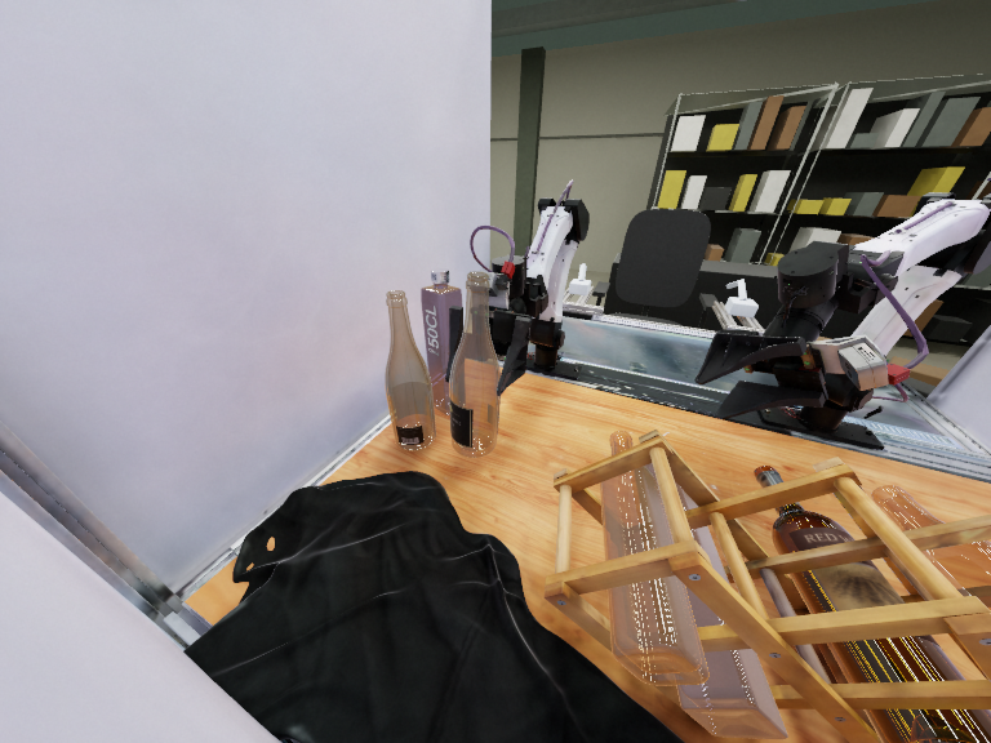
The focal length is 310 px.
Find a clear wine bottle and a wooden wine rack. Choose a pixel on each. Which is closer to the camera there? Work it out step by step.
Clear wine bottle: pixel (479, 381), depth ≈ 45.5 cm
Wooden wine rack: pixel (888, 542), depth ≈ 22.5 cm
Comparison: 22.5 < 45.5
Closer: wooden wine rack
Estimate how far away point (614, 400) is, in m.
0.770
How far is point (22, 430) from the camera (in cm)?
29.5
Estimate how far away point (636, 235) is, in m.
1.946
